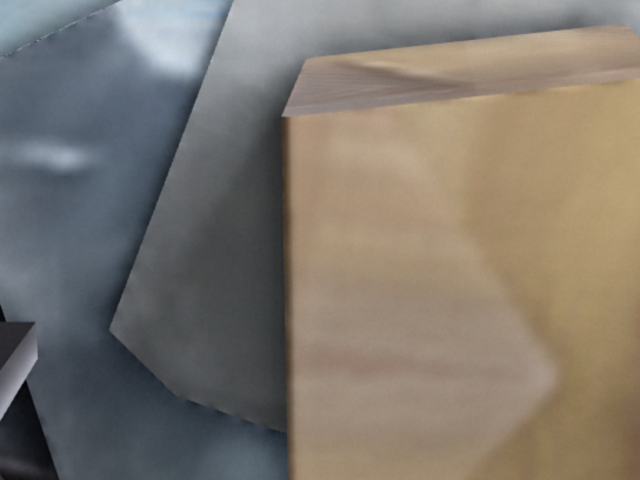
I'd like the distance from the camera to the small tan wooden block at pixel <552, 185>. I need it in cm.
11.5 centimetres

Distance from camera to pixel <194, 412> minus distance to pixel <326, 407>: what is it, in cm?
3.4 centimetres

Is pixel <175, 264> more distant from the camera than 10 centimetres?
yep

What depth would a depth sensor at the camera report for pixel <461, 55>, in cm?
13.2 centimetres

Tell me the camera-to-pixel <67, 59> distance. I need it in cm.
14.6 centimetres

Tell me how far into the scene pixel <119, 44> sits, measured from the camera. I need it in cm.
14.5 centimetres

